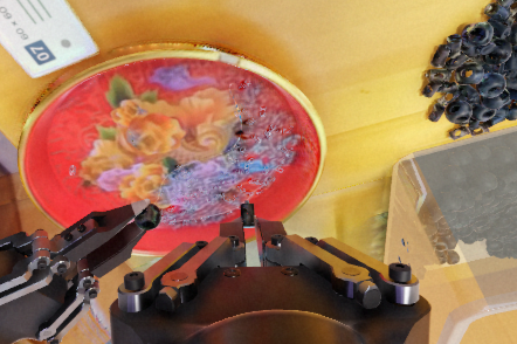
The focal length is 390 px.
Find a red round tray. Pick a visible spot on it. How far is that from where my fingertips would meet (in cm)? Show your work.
Where the fingertips would meet: pixel (247, 219), depth ≈ 23.0 cm
Red round tray: pixel (144, 108), depth ≈ 27.6 cm
Forward = object depth - fingertip depth = 27.6 - 23.0 = 4.6 cm
Right of the fingertips ≈ -6.9 cm
Down from the fingertips ≈ -6.9 cm
Straight-line distance = sqrt(forward^2 + right^2 + down^2) = sqrt(4.6^2 + (-6.9)^2 + (-6.9)^2) = 10.8 cm
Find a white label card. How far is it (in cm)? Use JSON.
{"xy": [48, 39], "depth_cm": 23.3}
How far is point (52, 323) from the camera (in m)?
0.263
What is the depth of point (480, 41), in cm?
25.2
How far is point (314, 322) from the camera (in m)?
0.084
